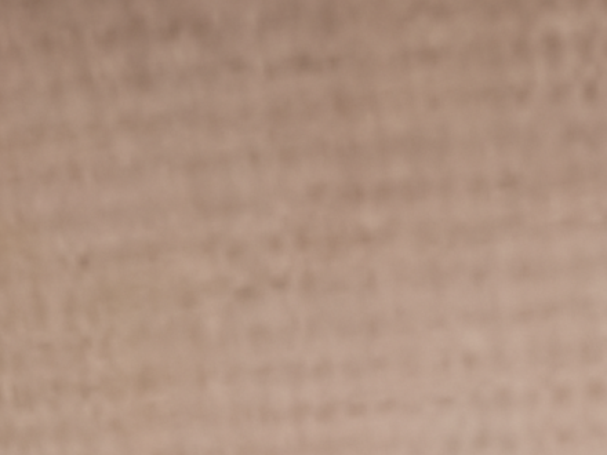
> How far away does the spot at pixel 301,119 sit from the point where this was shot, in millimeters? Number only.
314
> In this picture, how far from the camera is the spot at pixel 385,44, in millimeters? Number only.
311
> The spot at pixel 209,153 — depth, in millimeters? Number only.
316
